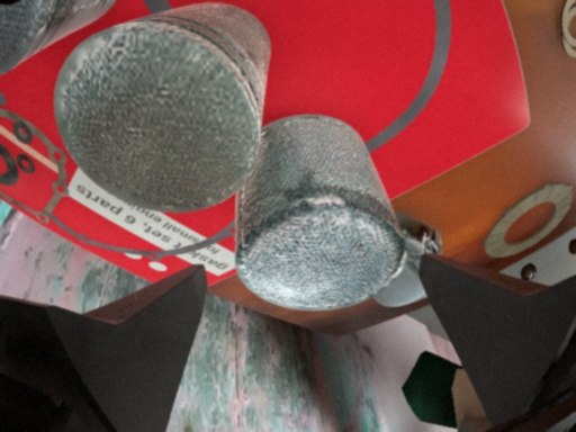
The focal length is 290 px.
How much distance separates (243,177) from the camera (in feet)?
0.241

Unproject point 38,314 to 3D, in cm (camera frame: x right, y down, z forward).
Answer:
(-4.2, 1.7, 3.4)

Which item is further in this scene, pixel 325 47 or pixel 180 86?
pixel 325 47

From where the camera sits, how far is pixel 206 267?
0.212 m

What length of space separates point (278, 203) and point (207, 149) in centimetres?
3.1

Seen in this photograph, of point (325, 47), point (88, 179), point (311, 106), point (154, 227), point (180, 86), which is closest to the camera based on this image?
point (180, 86)

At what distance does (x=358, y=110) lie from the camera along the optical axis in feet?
0.389

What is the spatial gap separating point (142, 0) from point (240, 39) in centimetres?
5.4

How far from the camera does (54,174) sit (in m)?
0.132

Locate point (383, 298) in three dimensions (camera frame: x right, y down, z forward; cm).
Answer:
(6.5, 5.6, 18.4)

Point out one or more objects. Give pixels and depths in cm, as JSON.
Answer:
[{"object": "ring-shaped clutch plate", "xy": [552, 195], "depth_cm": 16.8}, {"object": "silver piston", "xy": [332, 227], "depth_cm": 8.4}]

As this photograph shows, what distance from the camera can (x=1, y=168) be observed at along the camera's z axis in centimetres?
12.1

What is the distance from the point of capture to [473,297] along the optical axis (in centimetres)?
7.4

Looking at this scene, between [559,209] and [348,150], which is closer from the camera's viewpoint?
[348,150]

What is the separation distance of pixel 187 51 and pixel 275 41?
0.060 meters

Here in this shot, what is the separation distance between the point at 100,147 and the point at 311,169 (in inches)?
2.50

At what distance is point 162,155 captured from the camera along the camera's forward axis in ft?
0.209

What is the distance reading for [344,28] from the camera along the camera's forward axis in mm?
91
